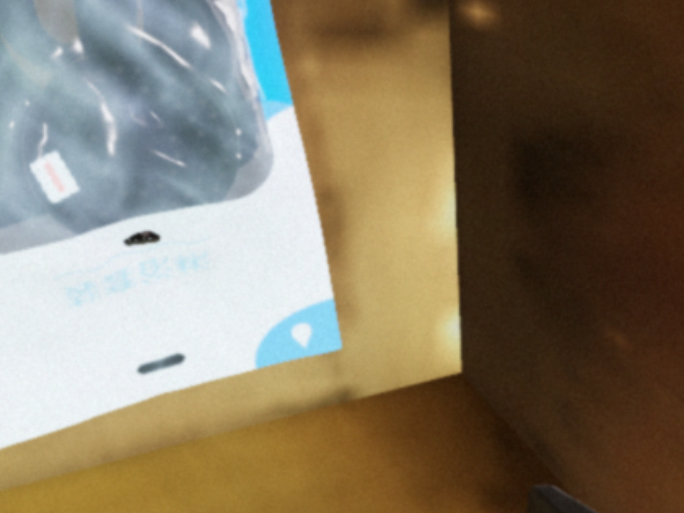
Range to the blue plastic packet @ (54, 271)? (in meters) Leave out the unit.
0.324

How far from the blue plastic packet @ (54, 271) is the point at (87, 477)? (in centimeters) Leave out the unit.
13.9

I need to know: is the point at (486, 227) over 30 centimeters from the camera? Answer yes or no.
Yes.

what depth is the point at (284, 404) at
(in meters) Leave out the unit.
0.443

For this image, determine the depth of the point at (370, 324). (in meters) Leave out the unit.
0.442

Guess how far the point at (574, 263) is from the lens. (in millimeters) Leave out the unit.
351

